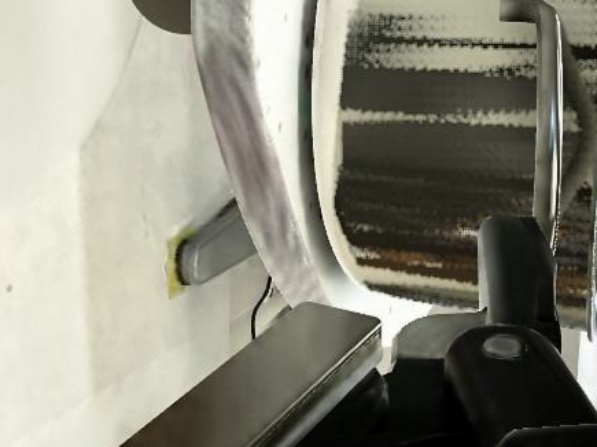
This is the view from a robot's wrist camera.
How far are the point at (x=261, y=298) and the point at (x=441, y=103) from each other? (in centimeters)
I'd say 185.2 centimeters.
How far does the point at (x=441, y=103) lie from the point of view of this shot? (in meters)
Looks like 0.231 meters.
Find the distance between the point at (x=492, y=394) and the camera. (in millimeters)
Depth: 114 millimeters.
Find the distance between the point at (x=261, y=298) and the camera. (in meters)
The point at (x=261, y=298) sits about 2.075 meters away.
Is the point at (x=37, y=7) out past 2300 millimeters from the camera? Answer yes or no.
no
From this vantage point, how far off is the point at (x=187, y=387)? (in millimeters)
1786 millimeters from the camera.
